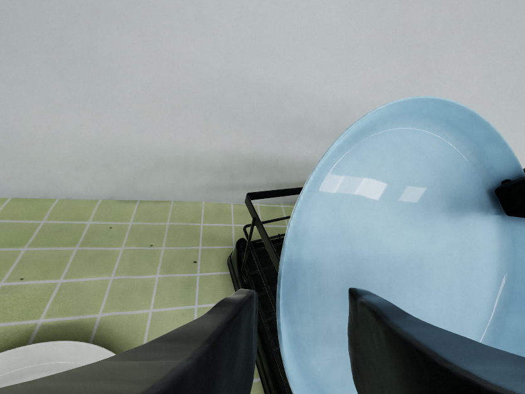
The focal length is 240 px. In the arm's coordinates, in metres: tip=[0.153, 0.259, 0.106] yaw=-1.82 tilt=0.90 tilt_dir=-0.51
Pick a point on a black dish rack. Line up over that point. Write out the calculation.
Black dish rack: pixel (282, 193)
Going straight down, the gripper lands at: (283, 340)
Error right in the picture: about 0.021 m
Error up in the picture: about 0.189 m
Picture right, in the arm's axes = (cos(yaw), sin(yaw)) = (cos(-1.82), sin(-1.82)) = (-0.247, -0.969)
Picture up, in the arm's axes = (-sin(yaw), cos(yaw)) = (0.969, -0.247)
Move = error right * picture right + error up * picture up = 0.021 * (-0.247, -0.969) + 0.189 * (0.969, -0.247) = (0.178, -0.067) m
Goal = tip + move = (0.153, 0.259) + (0.178, -0.067) = (0.331, 0.192) m
Length of the move = sqrt(0.178^2 + (-0.067)^2) = 0.190 m
Lined up already (within 0.02 m)? 0.190 >= 0.02, so no
